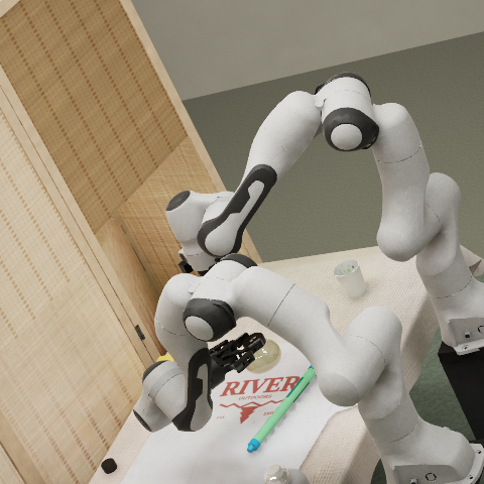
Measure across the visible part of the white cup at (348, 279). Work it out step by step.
Actual size ≈ 10.2 cm
Edges: (343, 261), (355, 299)
Size in the image = √((355 − 343)² + (299 − 261)²) = 40 px
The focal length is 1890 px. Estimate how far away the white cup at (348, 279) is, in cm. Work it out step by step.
Depth = focal length × actual size / size in the image = 1890 × 10.2 / 40 = 481.9 cm
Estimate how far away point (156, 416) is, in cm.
432.9
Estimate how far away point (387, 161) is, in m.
4.156
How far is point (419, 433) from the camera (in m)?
3.989
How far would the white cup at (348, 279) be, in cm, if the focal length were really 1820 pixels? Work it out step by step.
Depth = focal length × actual size / size in the image = 1820 × 10.2 / 40 = 464.1 cm
